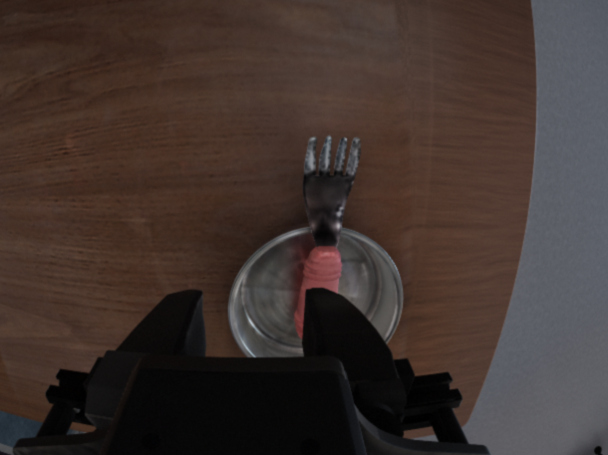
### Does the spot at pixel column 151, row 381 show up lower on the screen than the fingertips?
Yes.

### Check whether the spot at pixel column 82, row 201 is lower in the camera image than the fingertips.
No.

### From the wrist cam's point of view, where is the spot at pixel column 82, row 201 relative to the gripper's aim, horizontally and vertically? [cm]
Adjust 11.0 cm to the left and 1.0 cm up.

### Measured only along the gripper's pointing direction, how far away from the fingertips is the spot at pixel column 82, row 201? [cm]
9.8 cm from the fingertips.

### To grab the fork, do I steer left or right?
The fork? right.

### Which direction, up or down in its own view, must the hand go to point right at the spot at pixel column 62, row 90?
Up, in the image.

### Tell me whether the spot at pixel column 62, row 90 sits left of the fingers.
Yes

